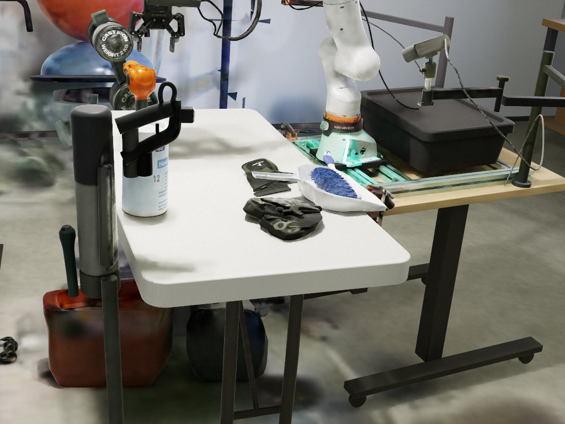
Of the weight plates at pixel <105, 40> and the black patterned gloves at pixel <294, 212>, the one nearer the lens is the black patterned gloves.
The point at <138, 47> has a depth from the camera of 2.15 m.
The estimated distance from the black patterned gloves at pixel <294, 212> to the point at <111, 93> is 1.38 m.
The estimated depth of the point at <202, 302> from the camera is 1.63 m.
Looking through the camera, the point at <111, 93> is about 3.00 m away.
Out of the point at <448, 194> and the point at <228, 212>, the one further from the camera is the point at <448, 194>.
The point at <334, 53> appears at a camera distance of 2.50 m.
